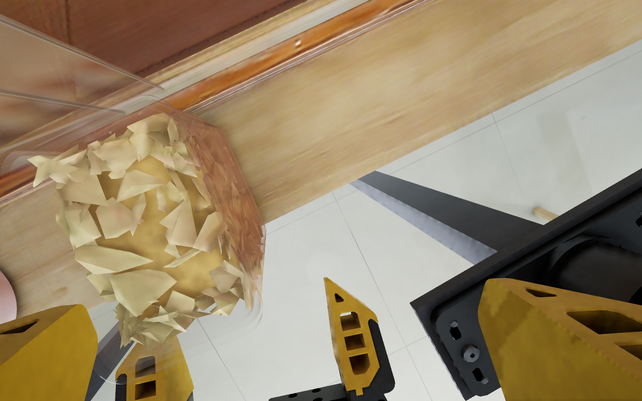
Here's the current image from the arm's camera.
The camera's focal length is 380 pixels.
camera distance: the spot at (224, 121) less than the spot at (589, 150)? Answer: Yes
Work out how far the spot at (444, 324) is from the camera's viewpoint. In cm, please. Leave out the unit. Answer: 24.6
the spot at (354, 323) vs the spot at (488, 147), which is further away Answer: spot at (488, 147)
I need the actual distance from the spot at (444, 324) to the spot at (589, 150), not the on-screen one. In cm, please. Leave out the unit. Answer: 141.1
